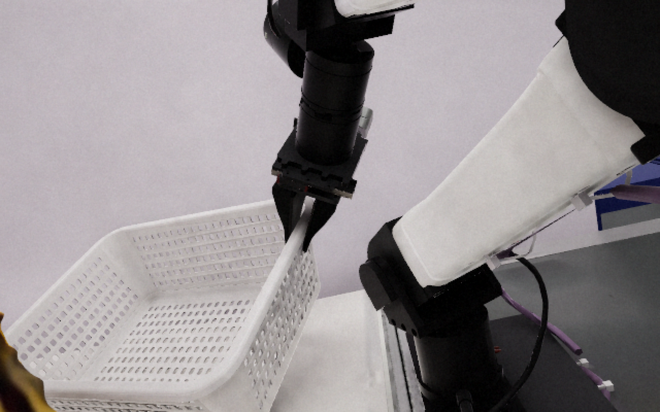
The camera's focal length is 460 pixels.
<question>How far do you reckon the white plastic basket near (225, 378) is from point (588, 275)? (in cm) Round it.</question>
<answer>Close to 43cm.</answer>
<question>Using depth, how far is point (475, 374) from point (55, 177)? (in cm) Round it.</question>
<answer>About 65cm apart.</answer>
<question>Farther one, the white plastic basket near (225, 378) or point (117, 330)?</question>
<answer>My answer is point (117, 330).</answer>
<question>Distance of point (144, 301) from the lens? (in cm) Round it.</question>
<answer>Depth: 66cm.</answer>
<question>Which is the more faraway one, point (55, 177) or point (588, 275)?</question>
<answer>My answer is point (55, 177).</answer>
